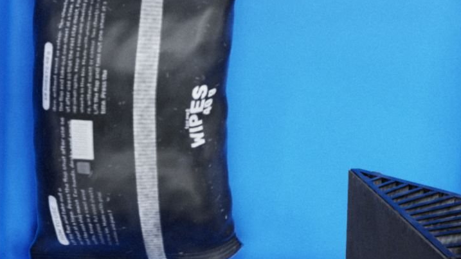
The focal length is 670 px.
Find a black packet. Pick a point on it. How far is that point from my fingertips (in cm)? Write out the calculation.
Where the fingertips would meet: at (171, 194), depth ~ 19.5 cm
Black packet: at (144, 159), depth ~ 23.4 cm
Forward = object depth - fingertip depth = 23.4 - 19.5 = 3.9 cm
Right of the fingertips ~ -0.9 cm
Down from the fingertips ~ -0.5 cm
Distance = sqrt(forward**2 + right**2 + down**2) = sqrt(3.9**2 + (-0.9)**2 + (-0.5)**2) = 4.0 cm
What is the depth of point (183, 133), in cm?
23.5
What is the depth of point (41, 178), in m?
0.24
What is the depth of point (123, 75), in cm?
22.8
